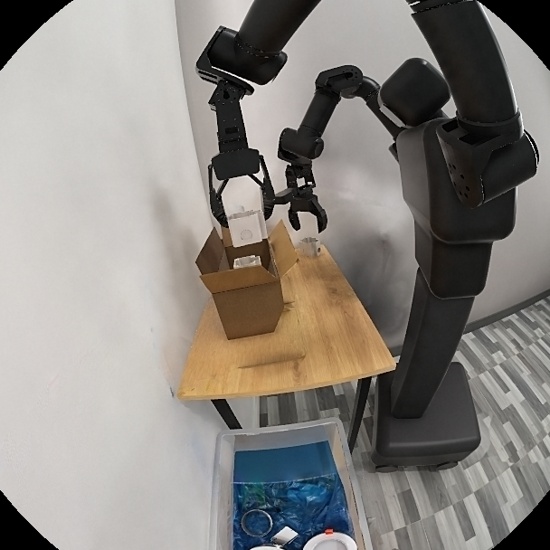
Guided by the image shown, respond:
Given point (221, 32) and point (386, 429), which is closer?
point (221, 32)

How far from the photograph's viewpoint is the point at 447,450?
53.6 centimetres

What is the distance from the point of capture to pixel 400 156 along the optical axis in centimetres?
50.1

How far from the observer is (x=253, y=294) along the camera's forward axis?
468 millimetres

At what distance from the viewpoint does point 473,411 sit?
24.08 inches

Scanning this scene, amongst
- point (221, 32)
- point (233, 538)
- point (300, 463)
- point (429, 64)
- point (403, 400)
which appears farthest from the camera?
point (403, 400)

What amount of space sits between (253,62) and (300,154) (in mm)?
406

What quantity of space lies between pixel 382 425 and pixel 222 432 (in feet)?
1.97

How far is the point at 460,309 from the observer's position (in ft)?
1.49

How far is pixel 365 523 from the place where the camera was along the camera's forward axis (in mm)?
264

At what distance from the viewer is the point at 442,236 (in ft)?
1.14

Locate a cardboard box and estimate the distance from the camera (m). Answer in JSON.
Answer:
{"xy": [251, 297], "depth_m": 0.470}

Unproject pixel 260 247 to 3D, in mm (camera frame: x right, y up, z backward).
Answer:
(-42, 83, -713)

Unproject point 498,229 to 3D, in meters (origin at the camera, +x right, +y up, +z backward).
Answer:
(0.399, 0.085, -0.286)

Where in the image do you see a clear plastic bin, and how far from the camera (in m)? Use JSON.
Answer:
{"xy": [306, 429], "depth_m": 0.525}

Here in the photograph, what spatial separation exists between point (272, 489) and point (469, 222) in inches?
29.94

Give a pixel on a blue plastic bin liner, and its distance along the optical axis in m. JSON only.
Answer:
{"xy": [311, 478], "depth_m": 0.469}

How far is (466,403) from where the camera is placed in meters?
0.65

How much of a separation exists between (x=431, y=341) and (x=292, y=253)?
17.28 inches

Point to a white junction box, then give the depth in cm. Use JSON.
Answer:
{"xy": [243, 232], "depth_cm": 43.5}

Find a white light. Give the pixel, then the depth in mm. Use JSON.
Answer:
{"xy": [324, 542], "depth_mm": 291}

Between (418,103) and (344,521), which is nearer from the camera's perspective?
(418,103)
